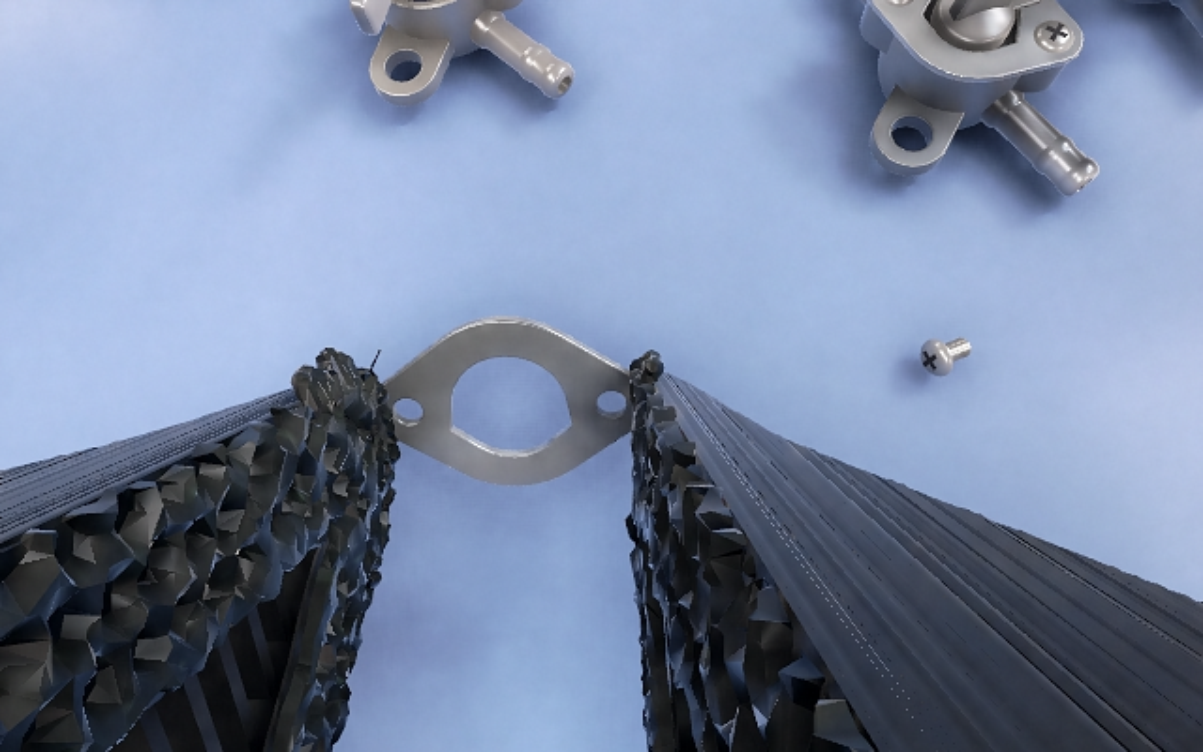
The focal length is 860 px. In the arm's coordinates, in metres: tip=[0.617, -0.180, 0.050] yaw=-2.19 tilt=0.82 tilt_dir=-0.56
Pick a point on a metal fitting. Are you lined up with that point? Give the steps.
Metal fitting: pixel (927, 46)
Where the gripper would land if lowered straight down: (542, 468)
Error right in the picture ≈ 0.056 m
Error up in the picture ≈ 0.058 m
Picture right, in the arm's axes = (cos(yaw), sin(yaw)) = (cos(-2.19), sin(-2.19)) = (-0.580, -0.814)
Picture up, in the arm's axes = (-sin(yaw), cos(yaw)) = (0.814, -0.580)
Move = error right * picture right + error up * picture up = 0.056 * (-0.580, -0.814) + 0.058 * (0.814, -0.580) = (0.015, -0.079) m
Goal = tip + move = (0.617, -0.180) + (0.015, -0.079) = (0.632, -0.259) m
Length of the move = sqrt(0.015^2 + (-0.079)^2) = 0.080 m
Lined up (within 0.02 m)? 0.080 >= 0.02, so no
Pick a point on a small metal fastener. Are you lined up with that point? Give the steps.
Small metal fastener: pixel (933, 350)
Where the gripper would land if lowered straight down: (542, 468)
Error right in the picture ≈ 0.055 m
Error up in the picture ≈ 0.016 m
Picture right, in the arm's axes = (cos(yaw), sin(yaw)) = (cos(-2.19), sin(-2.19)) = (-0.580, -0.814)
Picture up, in the arm's axes = (-sin(yaw), cos(yaw)) = (0.814, -0.580)
Move = error right * picture right + error up * picture up = 0.055 * (-0.580, -0.814) + 0.016 * (0.814, -0.580) = (-0.019, -0.054) m
Goal = tip + move = (0.617, -0.180) + (-0.019, -0.054) = (0.598, -0.234) m
Length of the move = sqrt((-0.019)^2 + (-0.054)^2) = 0.057 m
Lined up (within 0.02 m)? 0.057 >= 0.02, so no
